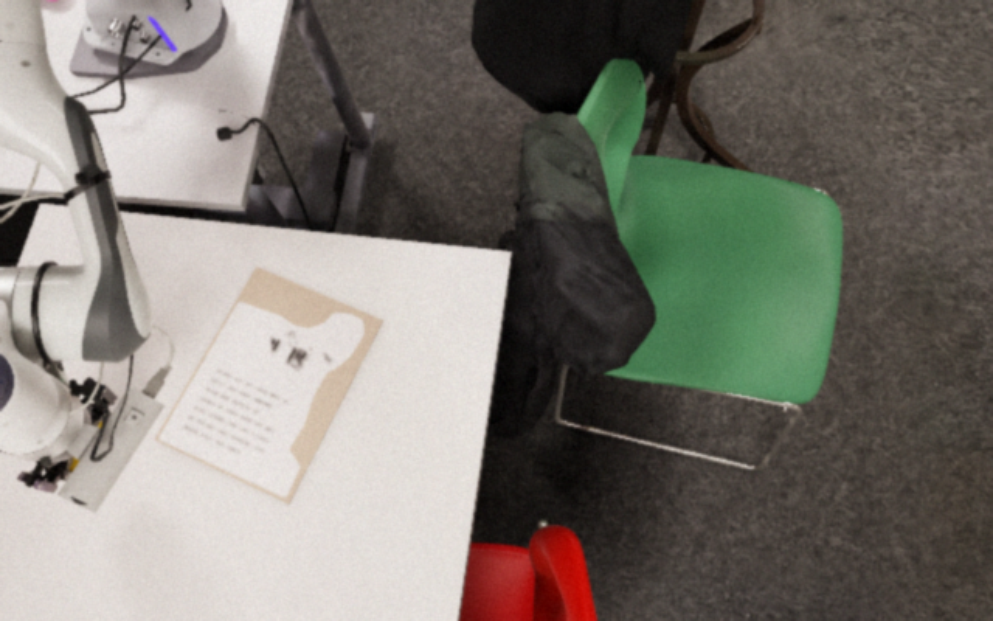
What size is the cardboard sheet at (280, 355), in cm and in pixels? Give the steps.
True size ≈ 28.8 cm
Opposite edges: (221, 471), (314, 291)
Size in pixels = √((314 − 221)² + (471 − 291)²) = 203 px
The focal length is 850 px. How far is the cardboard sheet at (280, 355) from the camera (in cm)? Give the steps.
Distance from the camera = focal length × true size / size in pixels = 850 × 28.8 / 203 = 120.6 cm
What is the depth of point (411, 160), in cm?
218.5
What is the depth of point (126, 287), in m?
0.84
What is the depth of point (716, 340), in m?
1.52
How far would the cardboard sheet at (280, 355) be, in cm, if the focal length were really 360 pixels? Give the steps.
Distance from the camera = focal length × true size / size in pixels = 360 × 28.8 / 203 = 51.1 cm
